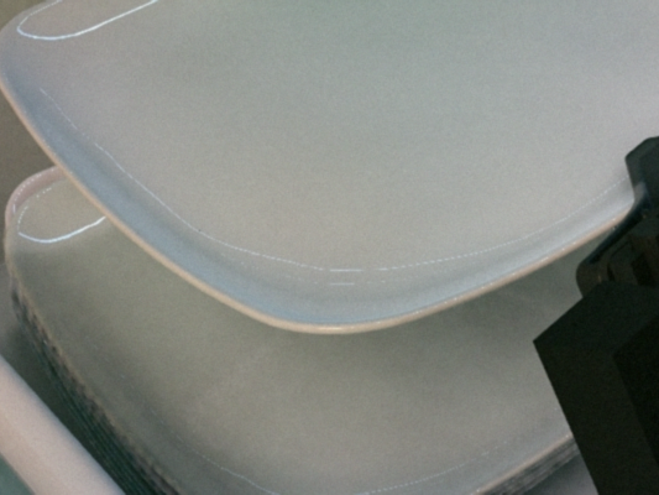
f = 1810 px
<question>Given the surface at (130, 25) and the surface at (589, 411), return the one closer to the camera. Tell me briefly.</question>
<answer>The surface at (589, 411) is closer to the camera.</answer>
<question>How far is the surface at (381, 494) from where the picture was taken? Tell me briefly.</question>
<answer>I'd estimate 63.5 centimetres.</answer>
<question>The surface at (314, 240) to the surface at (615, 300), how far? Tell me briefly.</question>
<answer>About 18.0 centimetres apart.</answer>
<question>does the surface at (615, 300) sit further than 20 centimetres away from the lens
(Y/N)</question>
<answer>Y</answer>
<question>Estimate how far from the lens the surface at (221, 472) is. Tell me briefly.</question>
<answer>That's 65.1 centimetres.</answer>
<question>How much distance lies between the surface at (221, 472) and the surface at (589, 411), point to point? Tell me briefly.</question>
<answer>Around 26.9 centimetres, point to point.</answer>
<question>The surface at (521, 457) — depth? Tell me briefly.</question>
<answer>I'd say 62.7 centimetres.</answer>
